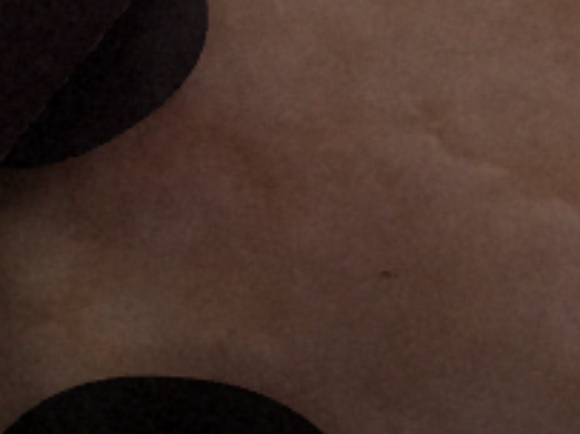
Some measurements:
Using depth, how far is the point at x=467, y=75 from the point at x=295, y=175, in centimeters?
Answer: 5.0 cm.
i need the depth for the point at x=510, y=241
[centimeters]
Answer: 18.5 cm.
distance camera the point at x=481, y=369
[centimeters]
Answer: 17.5 cm.
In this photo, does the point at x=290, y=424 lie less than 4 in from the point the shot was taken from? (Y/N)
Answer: N.
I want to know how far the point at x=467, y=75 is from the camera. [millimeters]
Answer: 197 mm.
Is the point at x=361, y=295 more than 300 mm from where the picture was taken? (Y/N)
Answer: N.
